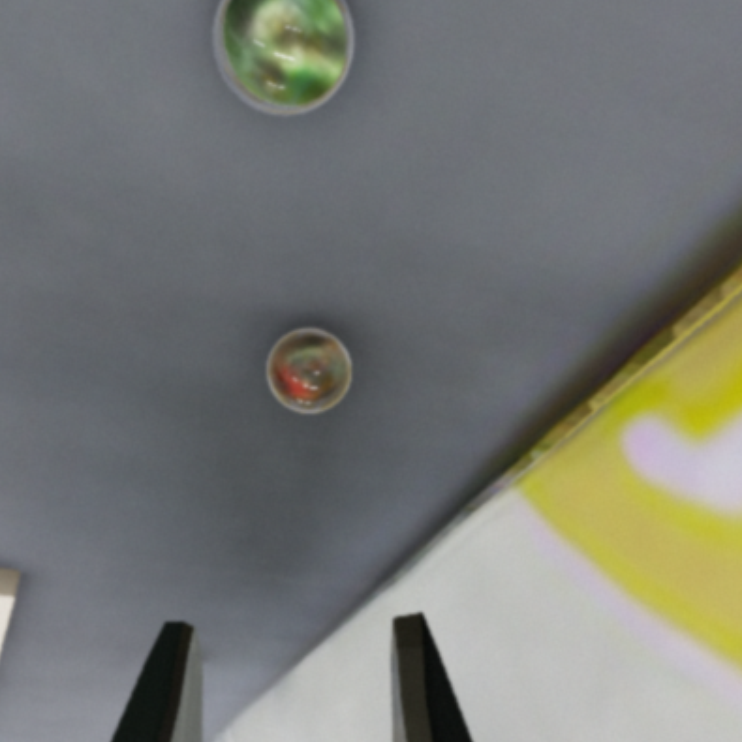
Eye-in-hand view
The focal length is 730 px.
[request] Along the viewing direction, how far away is the brown red marble near column 307, row 374, in centimeters?
[reply] 11.1 cm.
[request] Do you know how wide the brown red marble near column 307, row 374 is, in centimeters?
[reply] 1.3 cm.
[request] Let me check the distance from the green marble near column 293, row 12 to the brown red marble near column 307, row 374. I need it in centimeters.
[reply] 5.4 cm.
[request] Quick one: depth of the green marble near column 293, row 12, in centimeters?
[reply] 6.8 cm.
